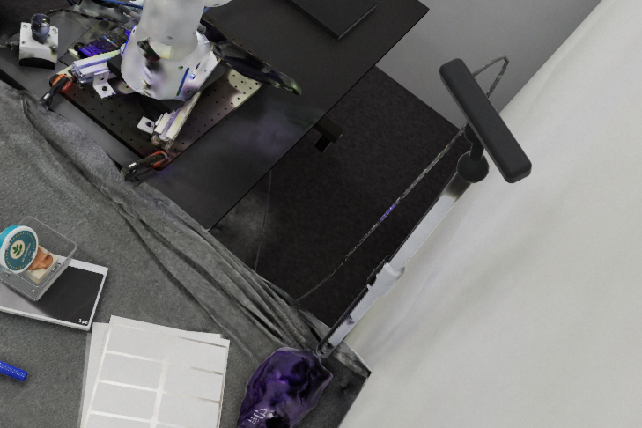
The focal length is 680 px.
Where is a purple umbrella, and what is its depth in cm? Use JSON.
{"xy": [260, 423], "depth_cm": 110.0}
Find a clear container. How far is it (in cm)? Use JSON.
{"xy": [62, 247], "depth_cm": 113.5}
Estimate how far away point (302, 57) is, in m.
1.765
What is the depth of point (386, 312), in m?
1.667
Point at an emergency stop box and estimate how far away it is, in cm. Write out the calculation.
Position in the image: (46, 38)
Opposite edges: (6, 41), (58, 41)
Span in the image = 58 - 6 = 52 px
True span ≈ 10.4 cm
Distance = focal length × true span / span in the image = 680 × 10.4 / 52 = 136.0 cm
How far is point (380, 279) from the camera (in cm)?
105.5
